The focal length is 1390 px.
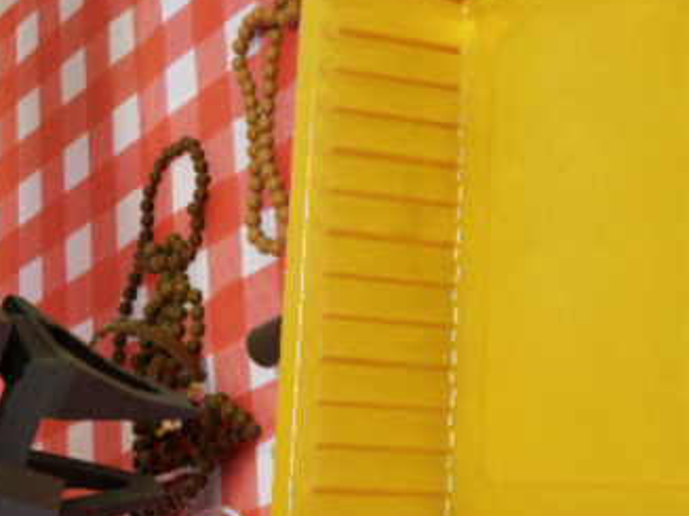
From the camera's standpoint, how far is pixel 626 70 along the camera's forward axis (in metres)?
0.456

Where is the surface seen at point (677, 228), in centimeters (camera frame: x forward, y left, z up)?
(42.9, -10.4, 0.9)

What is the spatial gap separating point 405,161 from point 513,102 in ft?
0.149

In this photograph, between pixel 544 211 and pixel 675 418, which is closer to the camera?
pixel 675 418

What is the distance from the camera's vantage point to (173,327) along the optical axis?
2.154ft

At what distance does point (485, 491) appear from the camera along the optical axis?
0.483 metres

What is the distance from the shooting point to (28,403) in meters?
0.483

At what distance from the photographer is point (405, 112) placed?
51.4 centimetres

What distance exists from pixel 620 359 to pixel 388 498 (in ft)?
0.336

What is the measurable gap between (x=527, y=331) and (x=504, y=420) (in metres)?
0.032

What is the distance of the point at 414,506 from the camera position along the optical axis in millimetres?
494

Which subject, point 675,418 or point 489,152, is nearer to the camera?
point 675,418

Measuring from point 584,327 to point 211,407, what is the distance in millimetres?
216

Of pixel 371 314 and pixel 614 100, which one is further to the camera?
pixel 371 314

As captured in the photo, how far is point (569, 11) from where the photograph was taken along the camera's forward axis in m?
0.482

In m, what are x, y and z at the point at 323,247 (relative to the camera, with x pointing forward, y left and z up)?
(0.497, 0.007, 0.004)

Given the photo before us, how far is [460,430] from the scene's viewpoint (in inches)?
19.61
